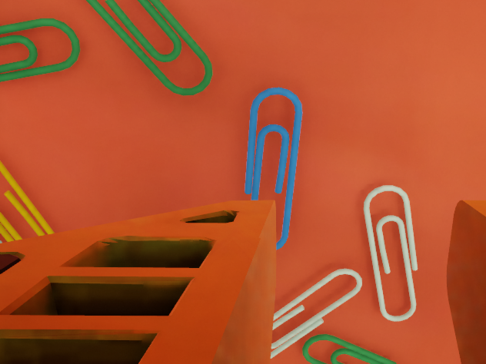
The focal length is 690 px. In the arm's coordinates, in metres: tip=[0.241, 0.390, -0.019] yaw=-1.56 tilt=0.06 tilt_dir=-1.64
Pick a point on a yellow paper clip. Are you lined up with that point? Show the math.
Yellow paper clip: at (44, 225)
Where the gripper would land: (328, 103)
Gap right in the image ≈ -0.053 m
Gap up in the image ≈ -0.022 m
Image right, in the arm's axes = (cos(yaw), sin(yaw)) = (cos(-1.56), sin(-1.56)) = (0.011, -1.000)
Image up, in the arm's axes = (-sin(yaw), cos(yaw)) = (1.000, 0.011)
Move = gap right × image right + gap up × image up = -0.053 × (0.011, -1.000) + (-0.022) × (1.000, 0.011) = (-0.023, 0.053) m
Goal = tip + move = (0.241, 0.390) + (-0.023, 0.053) = (0.218, 0.443) m
Distance to move = √((-0.023)² + 0.053²) = 0.058 m
Lined up (within 0.02 m)? 0.058 ≥ 0.02, so no
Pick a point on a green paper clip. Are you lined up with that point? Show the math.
Green paper clip: at (176, 44)
Where the gripper would land: (328, 103)
Gap right in the image ≈ -0.026 m
Gap up in the image ≈ 0.012 m
Image right, in the arm's axes = (cos(yaw), sin(yaw)) = (cos(-1.56), sin(-1.56)) = (0.011, -1.000)
Image up, in the arm's axes = (-sin(yaw), cos(yaw)) = (1.000, 0.011)
Move = gap right × image right + gap up × image up = -0.026 × (0.011, -1.000) + 0.012 × (1.000, 0.011) = (0.012, 0.026) m
Goal = tip + move = (0.241, 0.390) + (0.012, 0.026) = (0.253, 0.416) m
Distance to move = √(0.012² + 0.026²) = 0.029 m
Lined up (within 0.02 m)? 0.029 ≥ 0.02, so no
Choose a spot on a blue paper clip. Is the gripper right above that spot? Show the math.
Blue paper clip: at (293, 153)
Where the gripper would land: (328, 103)
Gap right in the image ≈ -0.007 m
Gap up in the image ≈ -0.009 m
Image right, in the arm's axes = (cos(yaw), sin(yaw)) = (cos(-1.56), sin(-1.56)) = (0.011, -1.000)
Image up, in the arm's axes = (-sin(yaw), cos(yaw)) = (1.000, 0.011)
Move = gap right × image right + gap up × image up = -0.007 × (0.011, -1.000) + (-0.009) × (1.000, 0.011) = (-0.009, 0.007) m
Goal = tip + move = (0.241, 0.390) + (-0.009, 0.007) = (0.232, 0.397) m
Distance to move = √((-0.009)² + 0.007²) = 0.011 m
Lined up (within 0.02 m)? 0.011 < 0.02, so yes
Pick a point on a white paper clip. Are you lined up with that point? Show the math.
White paper clip: at (379, 230)
Where the gripper would land: (328, 103)
Gap right in the image ≈ 0.010 m
Gap up in the image ≈ -0.027 m
Image right, in the arm's axes = (cos(yaw), sin(yaw)) = (cos(-1.56), sin(-1.56)) = (0.011, -1.000)
Image up, in the arm's axes = (-sin(yaw), cos(yaw)) = (1.000, 0.011)
Move = gap right × image right + gap up × image up = 0.010 × (0.011, -1.000) + (-0.027) × (1.000, 0.011) = (-0.027, -0.010) m
Goal = tip + move = (0.241, 0.390) + (-0.027, -0.010) = (0.214, 0.380) m
Distance to move = √((-0.027)² + (-0.010)²) = 0.029 m
Lined up (within 0.02 m)? 0.029 ≥ 0.02, so no
